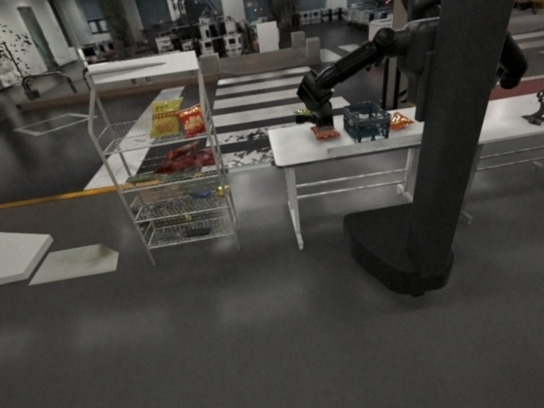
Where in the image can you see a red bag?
(178,159)

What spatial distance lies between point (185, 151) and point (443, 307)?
1.873 m

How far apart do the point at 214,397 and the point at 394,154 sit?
9.378 ft

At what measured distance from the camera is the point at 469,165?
48.25 inches

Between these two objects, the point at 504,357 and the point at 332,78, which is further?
the point at 504,357

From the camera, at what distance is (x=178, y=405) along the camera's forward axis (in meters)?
1.476

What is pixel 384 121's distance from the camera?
1802mm

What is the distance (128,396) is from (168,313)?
0.486m

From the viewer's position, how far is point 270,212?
2693mm

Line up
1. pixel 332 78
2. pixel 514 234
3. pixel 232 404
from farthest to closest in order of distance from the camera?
pixel 514 234, pixel 232 404, pixel 332 78

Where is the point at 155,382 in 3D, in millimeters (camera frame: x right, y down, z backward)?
(-610, 937, -1579)

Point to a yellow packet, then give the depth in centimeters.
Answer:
[160,114], 191.4 centimeters

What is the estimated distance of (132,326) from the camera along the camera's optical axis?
1883mm

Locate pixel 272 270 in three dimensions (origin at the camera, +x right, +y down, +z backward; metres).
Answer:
(0.002, 0.467, -2.125)

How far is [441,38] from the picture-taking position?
1070 millimetres

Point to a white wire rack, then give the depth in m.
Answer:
[149, 69], 1.833 m

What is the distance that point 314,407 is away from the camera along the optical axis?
139.9 centimetres

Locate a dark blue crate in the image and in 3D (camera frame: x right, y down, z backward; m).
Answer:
(358,137), at (0.528, -0.411, -1.851)

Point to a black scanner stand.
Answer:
[533, 117]

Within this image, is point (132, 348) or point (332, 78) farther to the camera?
point (132, 348)

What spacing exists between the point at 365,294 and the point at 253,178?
1.779m

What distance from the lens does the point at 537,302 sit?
5.558ft
